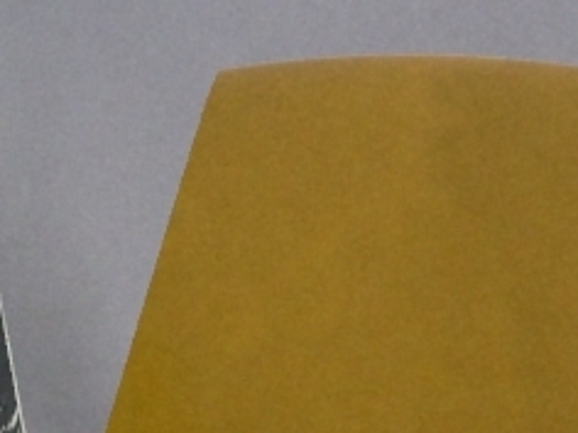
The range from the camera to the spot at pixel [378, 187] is 0.17 m.
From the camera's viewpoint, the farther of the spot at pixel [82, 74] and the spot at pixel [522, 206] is the spot at pixel [82, 74].
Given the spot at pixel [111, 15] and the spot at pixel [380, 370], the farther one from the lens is the spot at pixel [111, 15].
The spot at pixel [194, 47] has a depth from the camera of 0.36 m.
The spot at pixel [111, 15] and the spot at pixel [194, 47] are 0.03 m apart.
